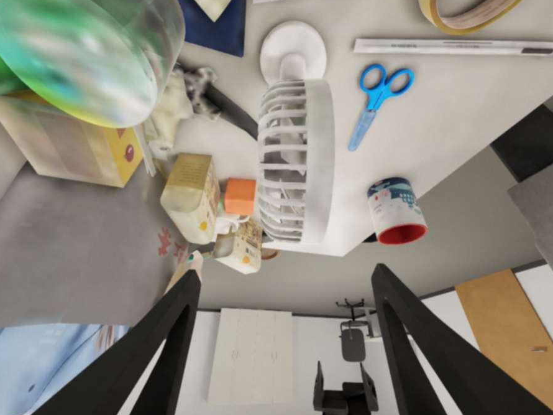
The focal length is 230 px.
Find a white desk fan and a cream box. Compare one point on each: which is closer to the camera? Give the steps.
White desk fan: at (286, 58), depth ≈ 22.6 cm
Cream box: at (186, 191), depth ≈ 31.9 cm
Depths: 22.6 < 31.9
Answer: white desk fan
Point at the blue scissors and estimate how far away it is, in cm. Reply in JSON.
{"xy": [378, 91], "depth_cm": 27.2}
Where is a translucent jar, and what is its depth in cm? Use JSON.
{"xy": [64, 34], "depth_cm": 13.2}
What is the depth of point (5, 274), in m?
0.209
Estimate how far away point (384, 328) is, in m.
0.103
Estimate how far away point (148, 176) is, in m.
0.336
